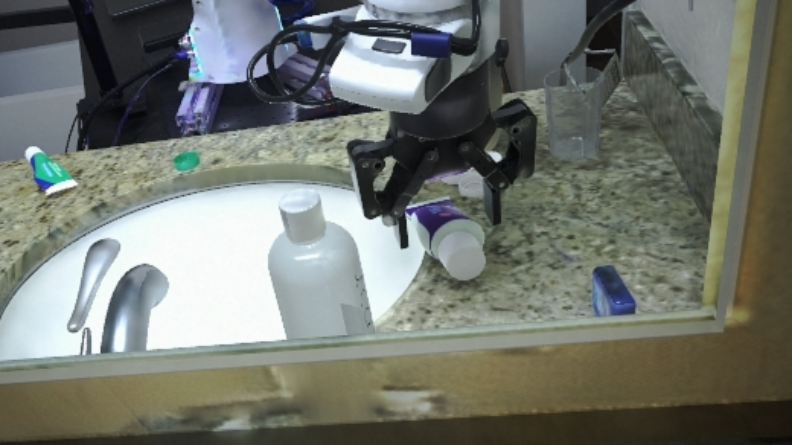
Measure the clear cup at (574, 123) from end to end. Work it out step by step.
Actual size ≈ 8.9 cm
Endpoints: (574, 67), (574, 161)
Size in the image = 161 - 67 = 94 px
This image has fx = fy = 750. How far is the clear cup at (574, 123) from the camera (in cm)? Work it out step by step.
Distance from the camera = focal length * actual size / size in the image = 750 * 8.9 / 94 = 71.0 cm
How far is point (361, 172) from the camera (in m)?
0.558
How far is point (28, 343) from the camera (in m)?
0.780
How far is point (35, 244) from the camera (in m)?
0.799
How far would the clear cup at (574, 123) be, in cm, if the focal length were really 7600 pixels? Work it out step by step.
Distance from the camera = focal length * actual size / size in the image = 7600 * 8.9 / 94 = 719.6 cm
